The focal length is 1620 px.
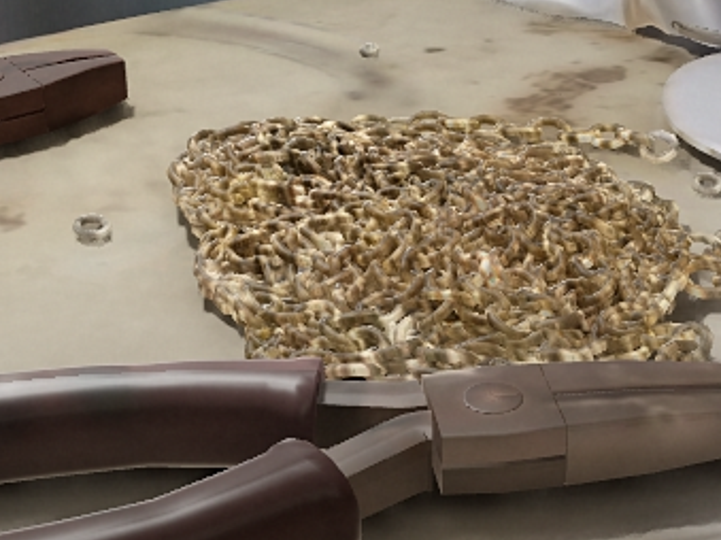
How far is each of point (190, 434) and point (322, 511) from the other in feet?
0.092

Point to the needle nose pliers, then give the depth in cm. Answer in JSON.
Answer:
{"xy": [320, 445], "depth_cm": 21.8}

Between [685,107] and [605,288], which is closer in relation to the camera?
[605,288]

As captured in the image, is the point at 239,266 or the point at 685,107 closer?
the point at 239,266

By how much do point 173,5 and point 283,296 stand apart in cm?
22.1

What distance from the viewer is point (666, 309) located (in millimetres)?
247

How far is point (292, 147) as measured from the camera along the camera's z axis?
0.289 m

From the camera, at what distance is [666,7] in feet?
1.199

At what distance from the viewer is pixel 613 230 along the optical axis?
26.4cm

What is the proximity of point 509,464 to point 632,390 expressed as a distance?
2.0 centimetres

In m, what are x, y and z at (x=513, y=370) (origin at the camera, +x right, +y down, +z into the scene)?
(0.021, 0.014, 0.220)

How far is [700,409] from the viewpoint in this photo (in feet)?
0.693

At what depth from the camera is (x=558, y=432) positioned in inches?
8.16

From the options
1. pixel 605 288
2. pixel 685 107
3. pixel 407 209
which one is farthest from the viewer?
pixel 685 107

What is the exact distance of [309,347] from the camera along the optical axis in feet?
0.799

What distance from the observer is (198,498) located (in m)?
0.191

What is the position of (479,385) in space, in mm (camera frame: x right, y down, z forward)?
(16, 15, 216)

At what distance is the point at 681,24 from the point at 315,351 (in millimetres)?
163
